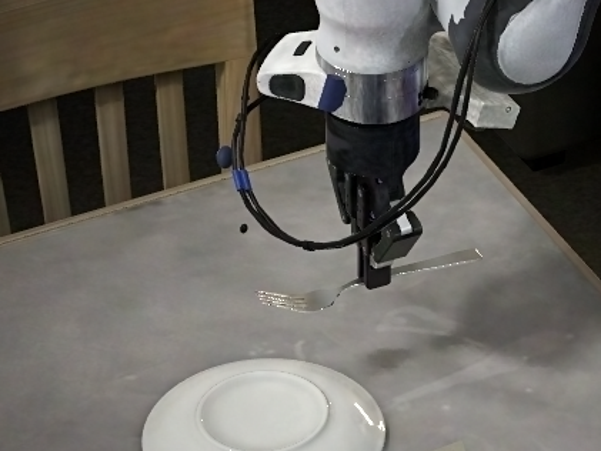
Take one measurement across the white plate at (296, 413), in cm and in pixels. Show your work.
Physical size ≈ 19.6 cm
Opposite edges: (142, 436), (385, 436)
Size in the image = 385 - 142 = 243 px
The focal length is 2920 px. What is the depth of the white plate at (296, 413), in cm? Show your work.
Depth = focal length × physical size / size in the image = 2920 × 19.6 / 243 = 235.5 cm
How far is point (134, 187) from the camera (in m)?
3.977
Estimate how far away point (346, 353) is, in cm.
245.8
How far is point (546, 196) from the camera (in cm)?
394.6
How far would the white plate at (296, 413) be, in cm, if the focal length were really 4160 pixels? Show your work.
Depth = focal length × physical size / size in the image = 4160 × 19.6 / 243 = 335.5 cm
